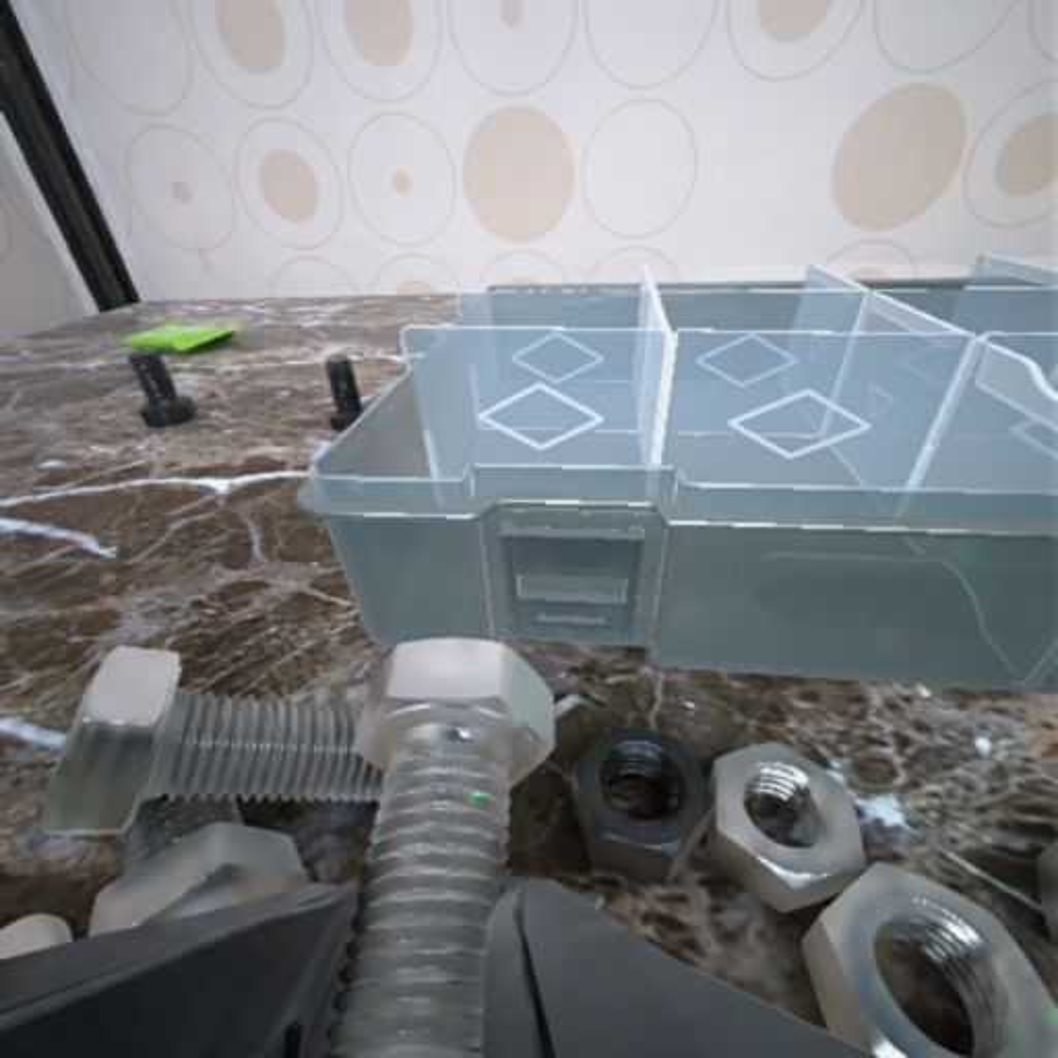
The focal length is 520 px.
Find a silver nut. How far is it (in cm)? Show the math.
Pixel: (753, 773)
Endpoints: (708, 849), (850, 801)
Apparent size = sqrt((850 - 708)**2 + (849 - 801)**2) = 150 px
Actual size ~ 2.4 cm
Distance = focal length * actual size / apparent size = 520 * 2.4 / 150 = 8.3 cm
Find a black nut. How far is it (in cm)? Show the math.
Pixel: (678, 780)
Endpoints: (572, 781), (706, 825)
Apparent size = sqrt((706 - 572)**2 + (825 - 781)**2) = 141 px
Actual size ~ 2.2 cm
Distance = focal length * actual size / apparent size = 520 * 2.2 / 141 = 8.1 cm
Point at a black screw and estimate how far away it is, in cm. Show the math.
Pixel: (151, 379)
Endpoints: (153, 349), (171, 427)
Apparent size = sqrt((171 - 153)**2 + (427 - 349)**2) = 80 px
Actual size ~ 3.6 cm
Distance = focal length * actual size / apparent size = 520 * 3.6 / 80 = 23.4 cm
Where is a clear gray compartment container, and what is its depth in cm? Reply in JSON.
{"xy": [612, 515], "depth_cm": 10.0}
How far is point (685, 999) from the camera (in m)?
0.02
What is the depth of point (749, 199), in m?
0.48
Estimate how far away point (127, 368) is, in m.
0.34
